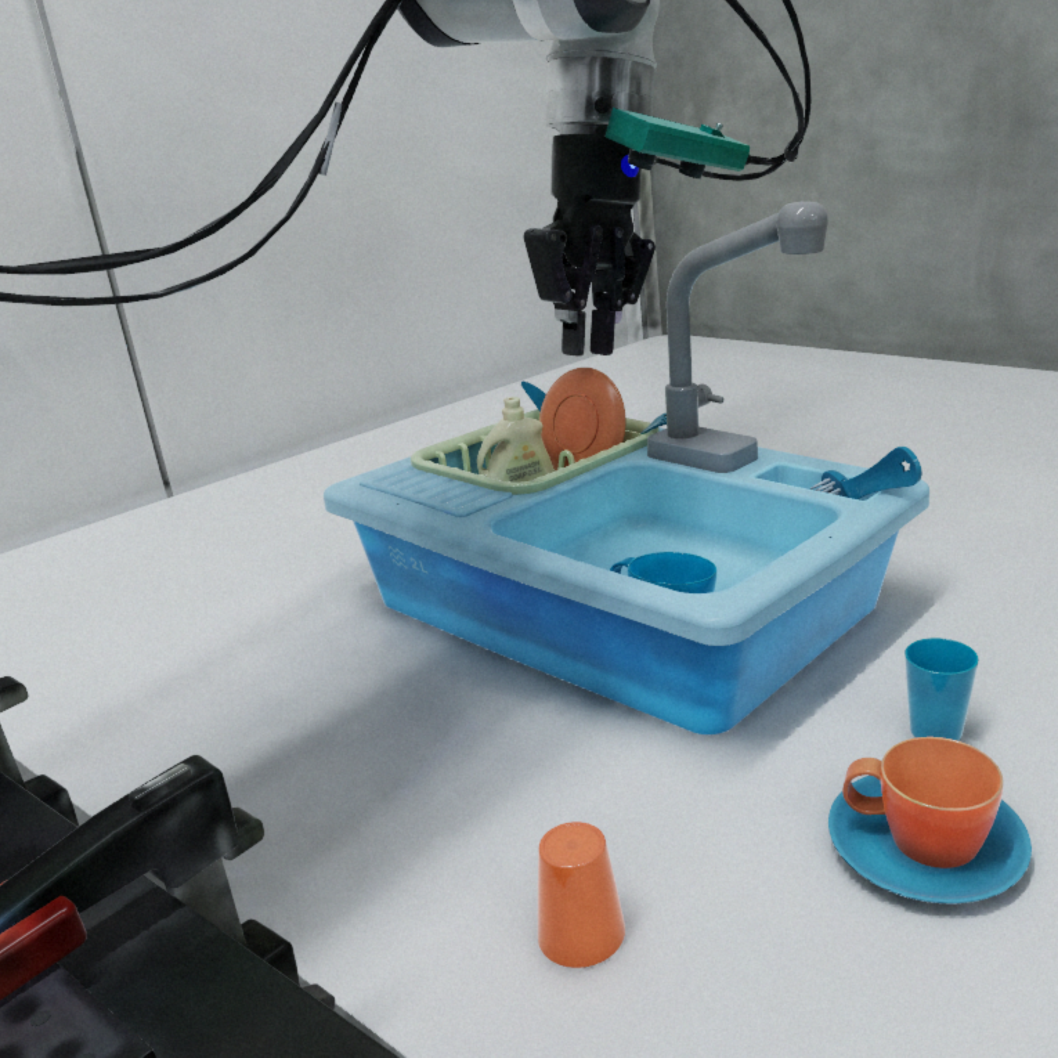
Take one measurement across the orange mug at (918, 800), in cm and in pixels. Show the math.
Real size ~ 6.2 cm
Opposite edges: (896, 845), (949, 738)
Size in the image = sqrt((949 - 896)**2 + (845 - 738)**2) = 119 px
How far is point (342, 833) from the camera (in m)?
0.534
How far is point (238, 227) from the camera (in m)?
1.070
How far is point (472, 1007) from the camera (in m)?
0.423
